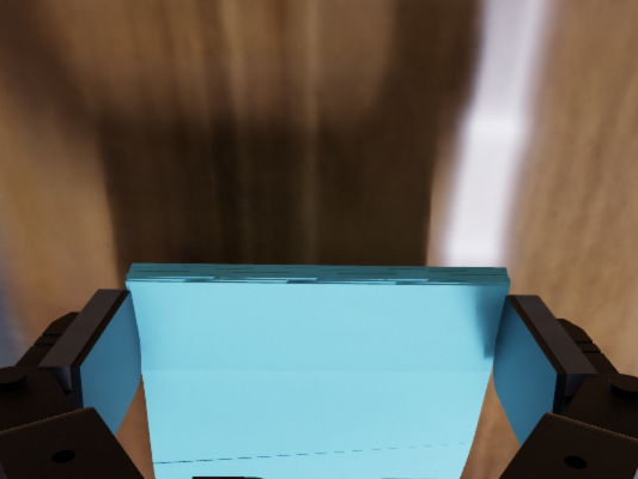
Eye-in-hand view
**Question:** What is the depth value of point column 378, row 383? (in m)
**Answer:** 0.160 m or so.

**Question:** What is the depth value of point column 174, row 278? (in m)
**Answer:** 0.143 m or so.

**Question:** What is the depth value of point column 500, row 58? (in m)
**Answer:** 0.158 m or so.

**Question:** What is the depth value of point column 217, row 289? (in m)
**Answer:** 0.143 m or so.

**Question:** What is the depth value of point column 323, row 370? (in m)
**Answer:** 0.157 m or so.

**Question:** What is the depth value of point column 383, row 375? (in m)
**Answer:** 0.158 m or so.

